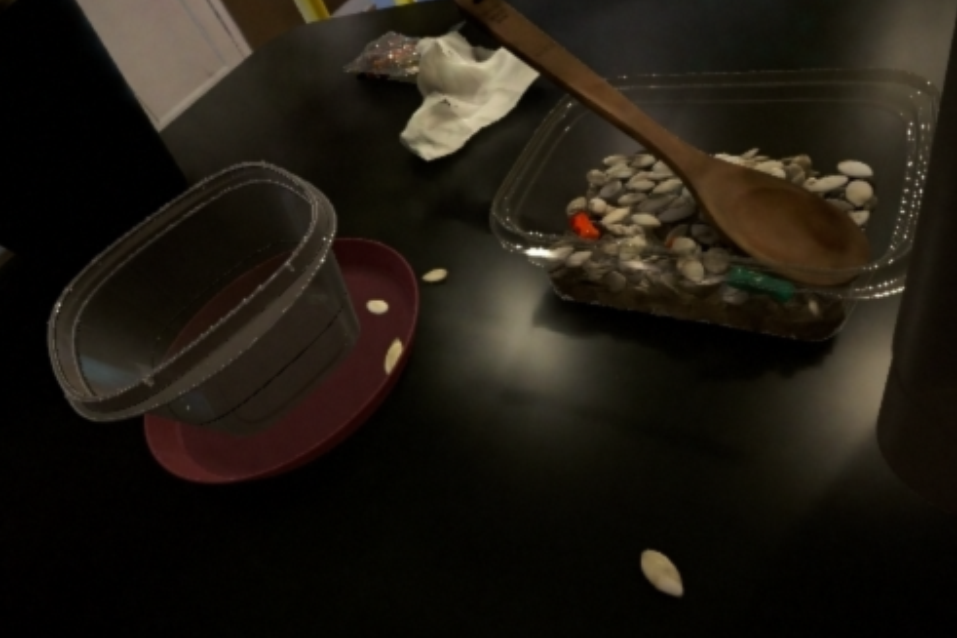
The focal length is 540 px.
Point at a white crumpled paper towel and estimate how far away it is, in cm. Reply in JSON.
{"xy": [427, 131], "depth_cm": 44.7}
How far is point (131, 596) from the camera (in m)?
0.276
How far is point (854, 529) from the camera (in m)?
0.200
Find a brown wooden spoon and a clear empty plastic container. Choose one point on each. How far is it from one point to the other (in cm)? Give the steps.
Brown wooden spoon: pixel (749, 199), depth ≈ 25.7 cm
Clear empty plastic container: pixel (168, 342), depth ≈ 35.0 cm
Difference across the image ≈ 34.4 cm
Depth difference = 35.0 − 25.7 = 9.3 cm
Straight-line distance = √(difference across the image² + depth difference²) = √(34.4² + 9.3²) = 35.6 cm
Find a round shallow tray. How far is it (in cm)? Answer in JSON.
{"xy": [295, 445], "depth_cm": 30.2}
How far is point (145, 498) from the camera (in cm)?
31.6
